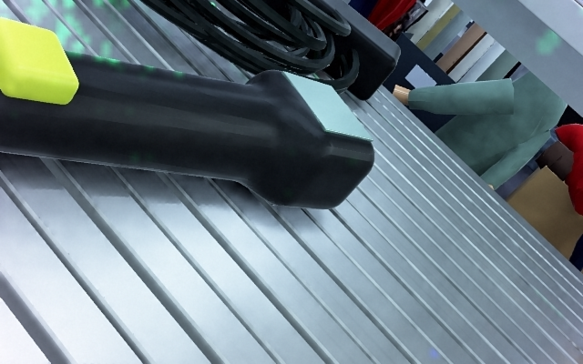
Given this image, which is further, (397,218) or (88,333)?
(397,218)

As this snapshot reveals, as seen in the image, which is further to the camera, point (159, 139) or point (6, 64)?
point (159, 139)

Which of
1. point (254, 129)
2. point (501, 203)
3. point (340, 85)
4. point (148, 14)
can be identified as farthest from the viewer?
point (501, 203)

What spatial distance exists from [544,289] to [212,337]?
261 millimetres

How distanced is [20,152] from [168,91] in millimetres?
47

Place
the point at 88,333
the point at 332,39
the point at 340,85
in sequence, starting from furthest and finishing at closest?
the point at 332,39, the point at 340,85, the point at 88,333

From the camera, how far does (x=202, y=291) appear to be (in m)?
0.20

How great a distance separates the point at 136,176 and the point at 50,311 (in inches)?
2.78

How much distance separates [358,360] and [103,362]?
0.09 metres

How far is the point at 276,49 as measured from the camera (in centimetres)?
32.3

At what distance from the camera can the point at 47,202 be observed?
0.603 ft

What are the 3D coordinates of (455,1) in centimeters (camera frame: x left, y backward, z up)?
(-13.6, -53.8, 15.0)

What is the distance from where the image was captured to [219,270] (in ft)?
0.68

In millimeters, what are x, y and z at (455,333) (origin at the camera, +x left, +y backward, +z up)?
(-69, -274, -64)

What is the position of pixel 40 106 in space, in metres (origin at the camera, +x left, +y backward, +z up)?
(0.066, -0.171, 0.020)

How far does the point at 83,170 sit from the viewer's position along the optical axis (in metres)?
0.20

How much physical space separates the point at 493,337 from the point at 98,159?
19.4 cm

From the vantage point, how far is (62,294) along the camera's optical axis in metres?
0.16

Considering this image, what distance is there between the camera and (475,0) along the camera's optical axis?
53.1cm

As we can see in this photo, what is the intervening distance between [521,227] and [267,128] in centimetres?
28.2

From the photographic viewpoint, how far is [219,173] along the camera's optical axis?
22.7 cm

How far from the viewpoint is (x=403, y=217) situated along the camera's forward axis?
13.09 inches
